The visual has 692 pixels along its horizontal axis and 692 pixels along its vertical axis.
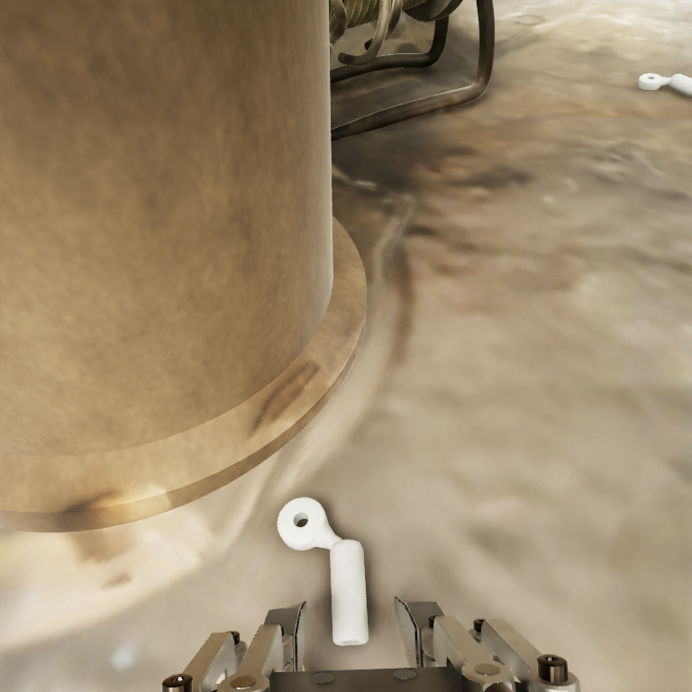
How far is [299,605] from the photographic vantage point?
0.193 m

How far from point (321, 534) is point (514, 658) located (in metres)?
0.123

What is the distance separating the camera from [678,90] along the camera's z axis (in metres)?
0.533

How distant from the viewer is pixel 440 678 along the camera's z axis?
120 mm

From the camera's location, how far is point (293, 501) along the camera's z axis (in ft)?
0.788

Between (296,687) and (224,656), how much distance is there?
0.022m

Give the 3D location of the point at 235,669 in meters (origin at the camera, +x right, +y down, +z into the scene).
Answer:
(-0.030, 0.088, 0.138)

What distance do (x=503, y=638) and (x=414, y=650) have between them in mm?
48

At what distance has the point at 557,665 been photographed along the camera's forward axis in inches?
4.03

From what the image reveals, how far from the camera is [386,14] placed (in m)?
0.425

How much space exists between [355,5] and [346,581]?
478 mm

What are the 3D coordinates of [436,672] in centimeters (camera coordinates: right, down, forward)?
(2.2, 8.0, 12.3)

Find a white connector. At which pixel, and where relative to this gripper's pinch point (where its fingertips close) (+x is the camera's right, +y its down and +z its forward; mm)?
[317,532], offset (-15, -25, 17)

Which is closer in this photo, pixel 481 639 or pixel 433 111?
pixel 481 639

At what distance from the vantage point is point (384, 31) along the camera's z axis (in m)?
0.432

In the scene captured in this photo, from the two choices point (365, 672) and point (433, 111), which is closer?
point (365, 672)

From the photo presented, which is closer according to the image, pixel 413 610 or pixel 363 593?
pixel 413 610

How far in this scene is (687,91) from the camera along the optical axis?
525 millimetres
